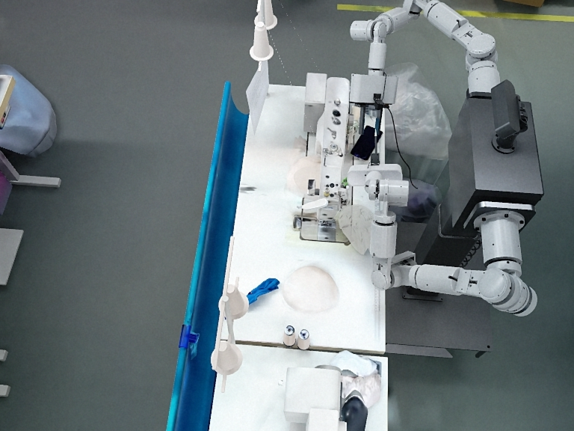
Query: The white sewing machine near (324, 117) is how far from the camera (meters)?
Result: 2.02 m
Query: Distance from point (197, 397) to point (205, 361) (meters)?
Result: 0.13 m
Query: Point (90, 156) closer than 1.5 m to the lens? Answer yes or no.
Result: no
Query: For this image, determine the depth of the white cloth near (343, 362). Use meters.
Result: 1.81 m
Query: how much deeper in the frame is point (205, 159) than point (197, 397)
Use meters.
Result: 1.13 m
Query: Say the depth of point (187, 62). Use meters.
Result: 3.42 m
